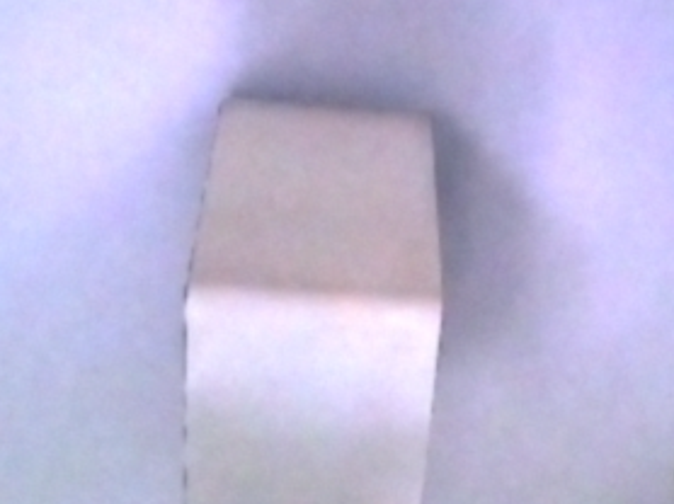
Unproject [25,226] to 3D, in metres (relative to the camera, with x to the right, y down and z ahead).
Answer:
(-0.033, -0.003, 0.157)

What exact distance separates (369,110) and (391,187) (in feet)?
0.05

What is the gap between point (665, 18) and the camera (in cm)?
14.4

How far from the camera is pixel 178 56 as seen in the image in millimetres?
147

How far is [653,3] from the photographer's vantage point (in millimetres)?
143

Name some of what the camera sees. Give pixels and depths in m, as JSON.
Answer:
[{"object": "white block", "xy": [263, 347], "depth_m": 0.118}]

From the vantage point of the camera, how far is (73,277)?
0.525ft

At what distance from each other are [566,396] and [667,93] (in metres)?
0.04

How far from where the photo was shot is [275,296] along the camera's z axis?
117mm

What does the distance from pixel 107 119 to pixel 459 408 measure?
0.05 metres

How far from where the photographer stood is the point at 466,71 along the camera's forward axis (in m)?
0.15

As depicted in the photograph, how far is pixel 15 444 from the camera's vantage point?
6.76 inches

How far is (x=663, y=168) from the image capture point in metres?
0.15

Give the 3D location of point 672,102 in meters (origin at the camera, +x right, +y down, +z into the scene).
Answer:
(0.034, -0.015, 0.148)
